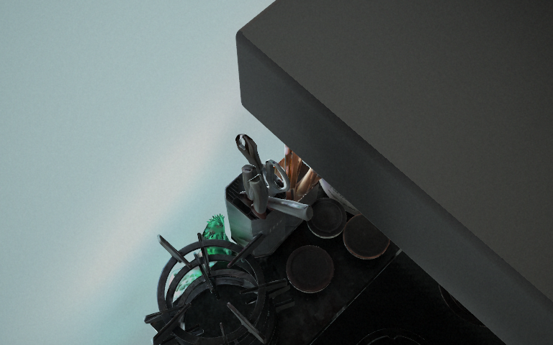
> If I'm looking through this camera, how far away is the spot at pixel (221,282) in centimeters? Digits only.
115.4
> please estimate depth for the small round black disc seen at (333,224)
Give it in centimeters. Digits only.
117.0
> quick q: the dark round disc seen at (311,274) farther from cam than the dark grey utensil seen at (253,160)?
Yes.
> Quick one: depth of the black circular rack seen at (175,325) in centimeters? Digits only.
102.9
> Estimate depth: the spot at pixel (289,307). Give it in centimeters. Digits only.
114.0
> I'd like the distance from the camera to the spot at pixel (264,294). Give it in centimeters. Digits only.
105.4
